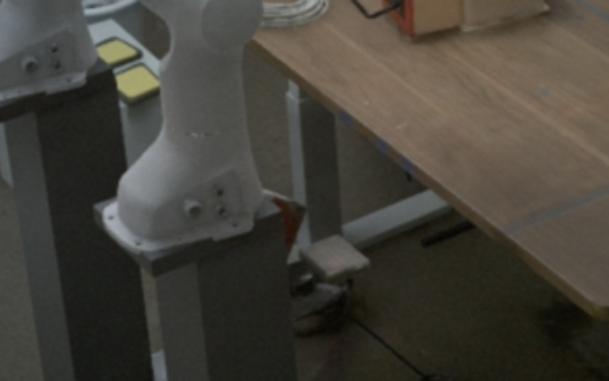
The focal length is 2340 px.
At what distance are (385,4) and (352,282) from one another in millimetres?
921

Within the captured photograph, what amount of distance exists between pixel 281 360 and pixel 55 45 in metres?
0.594

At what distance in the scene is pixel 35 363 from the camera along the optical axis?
4444 mm

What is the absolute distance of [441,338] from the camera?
14.510ft

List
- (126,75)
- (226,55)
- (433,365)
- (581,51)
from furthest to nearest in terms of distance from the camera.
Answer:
(126,75), (433,365), (581,51), (226,55)

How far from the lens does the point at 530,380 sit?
169.14 inches

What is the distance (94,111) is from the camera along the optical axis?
11.783ft

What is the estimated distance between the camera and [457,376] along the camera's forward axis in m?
4.320

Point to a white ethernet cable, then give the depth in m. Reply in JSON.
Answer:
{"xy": [276, 18], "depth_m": 3.682}

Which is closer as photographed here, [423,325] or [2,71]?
[2,71]

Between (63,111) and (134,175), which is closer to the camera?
(134,175)

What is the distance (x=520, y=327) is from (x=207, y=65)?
61.55 inches

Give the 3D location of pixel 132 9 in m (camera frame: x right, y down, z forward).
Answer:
(-0.366, -0.387, 5.000)

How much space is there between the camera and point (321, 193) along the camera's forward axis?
456.9 cm

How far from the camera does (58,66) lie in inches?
138.22

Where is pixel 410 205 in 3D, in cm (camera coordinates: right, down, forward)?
(21.5, 3.0, 476.3)

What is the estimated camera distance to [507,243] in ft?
10.330

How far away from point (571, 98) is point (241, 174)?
574 mm
